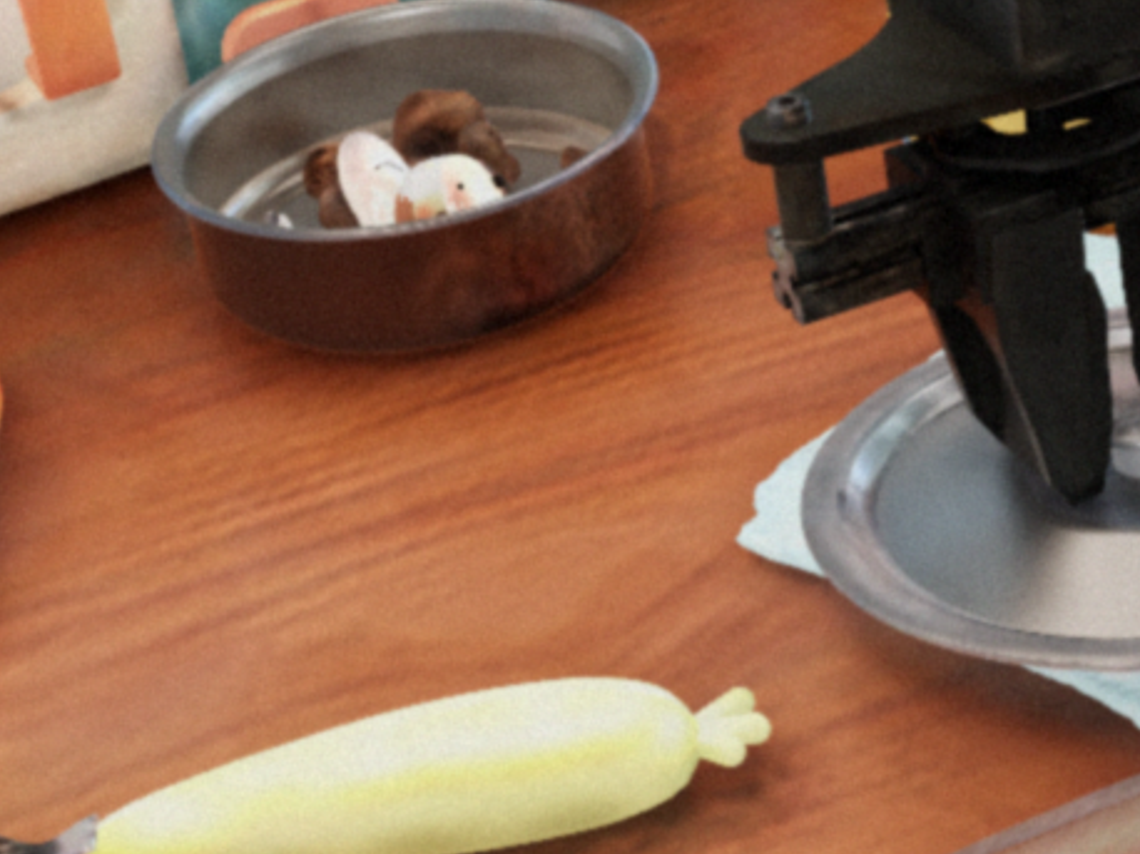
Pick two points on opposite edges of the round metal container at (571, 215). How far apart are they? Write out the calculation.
Physical size ≈ 9.6 cm
Opposite edges: (209, 289), (644, 40)
Size in the image = sqrt((644 - 209)^2 + (289 - 40)^2) = 501 px
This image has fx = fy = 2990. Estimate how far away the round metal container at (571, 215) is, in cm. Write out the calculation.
Depth = focal length * physical size / size in the image = 2990 * 9.6 / 501 = 57.3 cm
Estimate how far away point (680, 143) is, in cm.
59.9
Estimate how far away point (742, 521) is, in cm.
48.1
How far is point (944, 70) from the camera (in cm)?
40.5
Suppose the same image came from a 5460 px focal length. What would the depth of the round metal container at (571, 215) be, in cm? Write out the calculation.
Depth = focal length * physical size / size in the image = 5460 * 9.6 / 501 = 104.6 cm
